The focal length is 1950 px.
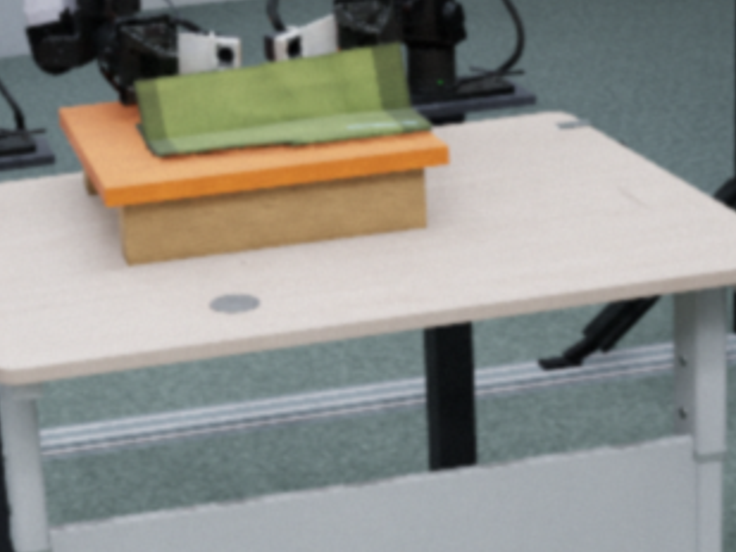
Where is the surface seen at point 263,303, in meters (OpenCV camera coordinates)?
(-0.101, 0.027, 1.898)

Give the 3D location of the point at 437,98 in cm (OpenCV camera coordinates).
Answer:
(8.6, -22.6, 252.1)

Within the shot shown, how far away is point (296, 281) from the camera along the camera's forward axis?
6.402ft

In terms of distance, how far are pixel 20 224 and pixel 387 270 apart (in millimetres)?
444

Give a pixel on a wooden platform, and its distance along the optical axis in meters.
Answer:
(358, 179), 2.051 meters

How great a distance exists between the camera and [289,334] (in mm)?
1830

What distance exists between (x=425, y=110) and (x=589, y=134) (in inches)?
8.62

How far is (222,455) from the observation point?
309.7 cm

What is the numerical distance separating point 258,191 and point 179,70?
0.828ft

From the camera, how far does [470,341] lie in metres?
2.65

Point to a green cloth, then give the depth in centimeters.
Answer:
[306, 96], 214.1 centimeters

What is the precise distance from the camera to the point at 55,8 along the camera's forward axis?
223.2cm

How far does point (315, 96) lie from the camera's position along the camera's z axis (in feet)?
7.03

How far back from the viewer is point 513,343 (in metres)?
3.50

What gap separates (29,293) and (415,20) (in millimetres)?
663

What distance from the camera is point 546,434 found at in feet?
10.33
